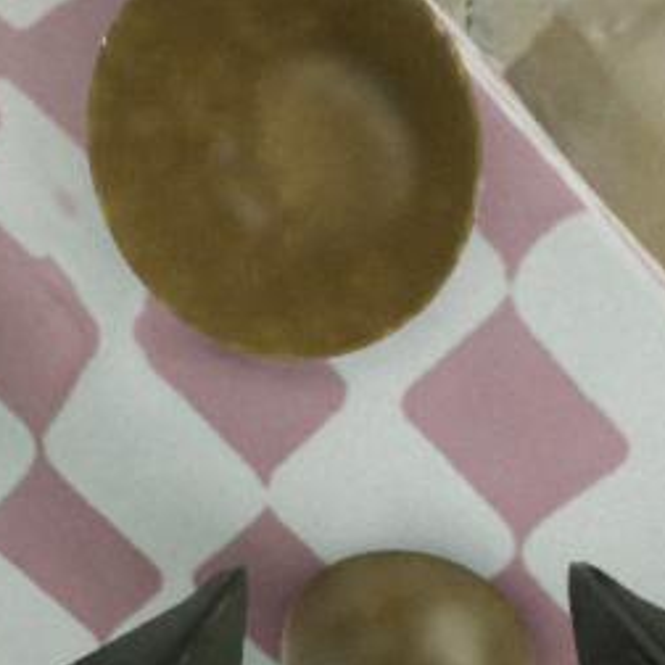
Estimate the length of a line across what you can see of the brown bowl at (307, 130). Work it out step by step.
Real size ≈ 11.9 cm
Edges: (87, 143), (482, 143)
Size in the image = 482 − 87 = 395 px
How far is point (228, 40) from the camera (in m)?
0.231
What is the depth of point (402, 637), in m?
0.285
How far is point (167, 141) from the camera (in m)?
0.241
